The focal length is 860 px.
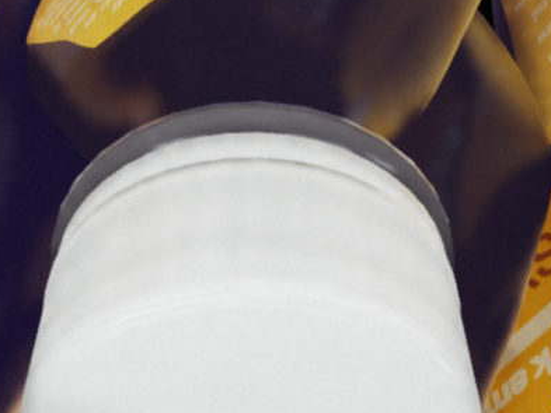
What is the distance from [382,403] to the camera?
0.06 metres

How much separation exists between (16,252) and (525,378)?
113 millimetres

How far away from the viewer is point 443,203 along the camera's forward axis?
13.0 centimetres

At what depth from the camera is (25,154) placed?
0.14 metres

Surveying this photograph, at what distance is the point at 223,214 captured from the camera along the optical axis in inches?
2.46

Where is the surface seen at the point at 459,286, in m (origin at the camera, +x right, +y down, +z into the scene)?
(0.027, 0.012, 0.127)

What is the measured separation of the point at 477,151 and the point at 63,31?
6.5cm

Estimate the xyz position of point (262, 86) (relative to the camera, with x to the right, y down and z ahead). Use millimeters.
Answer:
(-1, -12, 84)

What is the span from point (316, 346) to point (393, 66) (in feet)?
0.15

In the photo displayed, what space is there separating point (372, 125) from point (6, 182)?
6.8cm

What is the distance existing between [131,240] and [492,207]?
0.274 ft

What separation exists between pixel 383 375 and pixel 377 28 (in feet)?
0.15

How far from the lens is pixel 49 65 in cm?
12.1

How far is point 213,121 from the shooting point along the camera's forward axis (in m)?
0.07

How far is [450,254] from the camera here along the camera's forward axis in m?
0.08

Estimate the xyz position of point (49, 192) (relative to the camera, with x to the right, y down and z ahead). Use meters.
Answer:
(-0.036, -0.002, 0.137)

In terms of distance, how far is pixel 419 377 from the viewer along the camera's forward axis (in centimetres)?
6.2

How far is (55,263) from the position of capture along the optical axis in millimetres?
72
